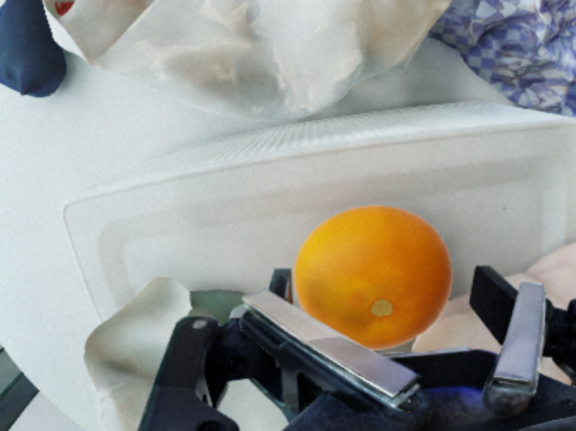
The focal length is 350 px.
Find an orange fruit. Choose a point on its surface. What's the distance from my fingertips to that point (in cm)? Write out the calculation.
Where the fingertips would meet: pixel (381, 275), depth ≈ 16.9 cm
Orange fruit: pixel (395, 269), depth ≈ 14.8 cm
Ahead = object depth - fingertip depth = 14.8 - 16.9 = -2.1 cm
Right of the fingertips ≈ 0.3 cm
Down from the fingertips ≈ -0.6 cm
Total distance = sqrt(ahead^2 + right^2 + down^2) = sqrt((-2.1)^2 + 0.3^2 + (-0.6)^2) = 2.2 cm
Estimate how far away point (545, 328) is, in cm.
8.9
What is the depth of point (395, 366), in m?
0.072
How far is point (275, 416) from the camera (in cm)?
14.2
